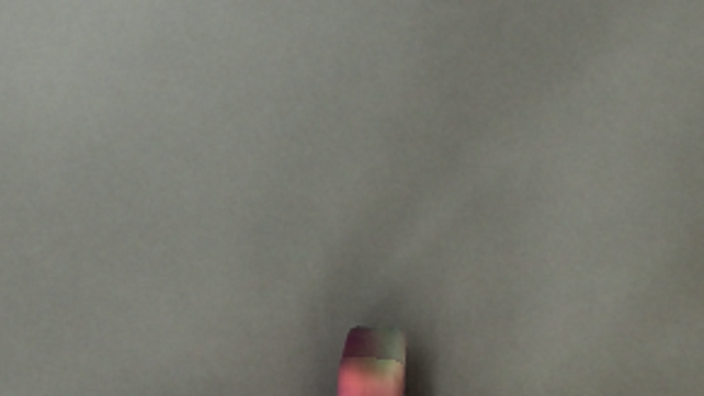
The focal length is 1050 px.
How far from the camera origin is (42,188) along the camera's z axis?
125 mm

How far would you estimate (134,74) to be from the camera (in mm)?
123

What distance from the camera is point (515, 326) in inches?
4.93

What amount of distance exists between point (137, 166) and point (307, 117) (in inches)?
0.83

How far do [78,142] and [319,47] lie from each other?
0.03 metres

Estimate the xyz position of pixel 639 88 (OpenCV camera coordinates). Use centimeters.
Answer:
(3.3, -1.3, 12.2)

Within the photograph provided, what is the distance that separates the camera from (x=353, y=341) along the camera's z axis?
4.70 inches

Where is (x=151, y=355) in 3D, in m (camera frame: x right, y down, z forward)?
(-0.024, 0.019, 0.127)

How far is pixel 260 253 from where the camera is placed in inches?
4.93

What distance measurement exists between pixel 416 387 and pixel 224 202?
0.104ft

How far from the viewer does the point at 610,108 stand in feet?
0.40

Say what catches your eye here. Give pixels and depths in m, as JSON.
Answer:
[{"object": "small red-pink bar", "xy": [362, 370], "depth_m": 0.114}]

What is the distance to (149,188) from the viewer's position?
0.409 ft

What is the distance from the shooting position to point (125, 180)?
12.5 centimetres
